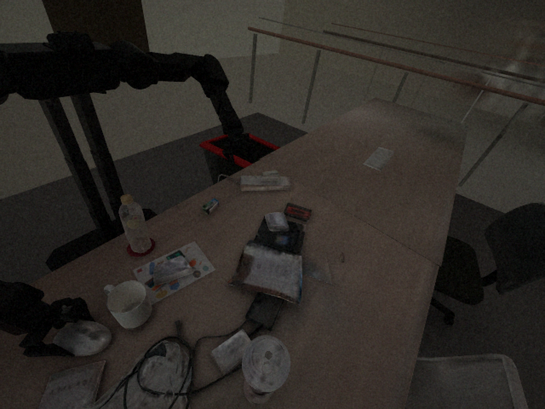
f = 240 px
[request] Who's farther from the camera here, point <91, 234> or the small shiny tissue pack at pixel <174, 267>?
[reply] point <91, 234>
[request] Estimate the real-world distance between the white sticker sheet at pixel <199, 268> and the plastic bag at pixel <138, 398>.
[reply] about 351 mm
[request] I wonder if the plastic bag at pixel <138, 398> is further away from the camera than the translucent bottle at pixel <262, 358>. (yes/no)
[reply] yes
